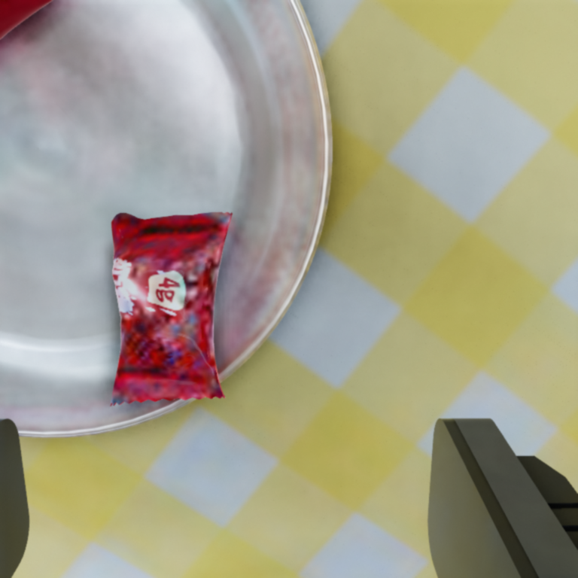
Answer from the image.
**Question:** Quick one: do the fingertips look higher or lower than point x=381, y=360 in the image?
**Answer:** lower

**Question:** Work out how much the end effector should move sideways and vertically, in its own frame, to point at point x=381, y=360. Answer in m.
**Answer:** right by 0.033m and down by 0.015m

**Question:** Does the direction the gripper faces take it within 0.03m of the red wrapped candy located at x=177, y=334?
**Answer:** yes

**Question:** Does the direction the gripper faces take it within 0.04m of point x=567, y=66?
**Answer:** no

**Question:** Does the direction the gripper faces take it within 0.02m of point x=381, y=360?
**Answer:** no

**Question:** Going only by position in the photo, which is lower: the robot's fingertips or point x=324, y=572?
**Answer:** point x=324, y=572

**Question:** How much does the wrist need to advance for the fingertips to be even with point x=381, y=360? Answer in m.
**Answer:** approximately 0.082m

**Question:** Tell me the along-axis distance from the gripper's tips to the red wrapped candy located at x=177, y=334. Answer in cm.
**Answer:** approximately 6.4cm

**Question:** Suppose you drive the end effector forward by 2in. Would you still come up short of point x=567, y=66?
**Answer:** yes

